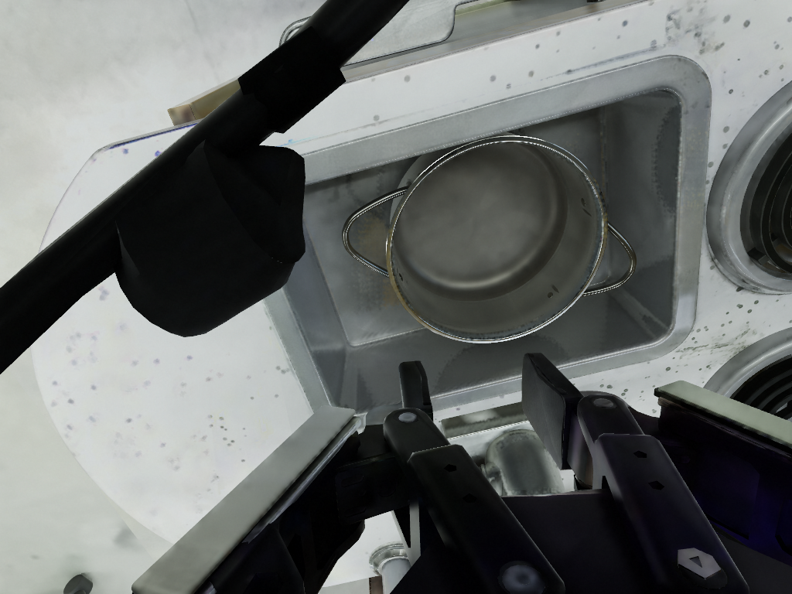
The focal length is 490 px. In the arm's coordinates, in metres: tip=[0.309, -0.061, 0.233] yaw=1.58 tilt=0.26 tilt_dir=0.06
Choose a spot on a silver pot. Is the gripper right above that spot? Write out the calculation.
Silver pot: pixel (502, 222)
Spot straight below the gripper: (414, 205)
Error right in the picture ≈ 0.061 m
Error up in the picture ≈ -0.016 m
Picture right, in the arm's axes = (cos(yaw), sin(yaw)) = (cos(1.58), sin(1.58)) = (-0.009, 1.000)
Picture up, in the arm's axes = (-sin(yaw), cos(yaw)) = (-1.000, -0.009)
Move = error right · picture right + error up · picture up = 0.061 · (-0.009, 1.000) + (-0.016) · (-1.000, -0.009) = (0.015, 0.061) m
New position = tip + move = (0.309, -0.061) + (0.015, 0.061) = (0.324, 0.000) m
Length of the move = √(0.015² + 0.061²) = 0.063 m
Lined up (within 0.02 m)? 0.063 ≥ 0.02, so no
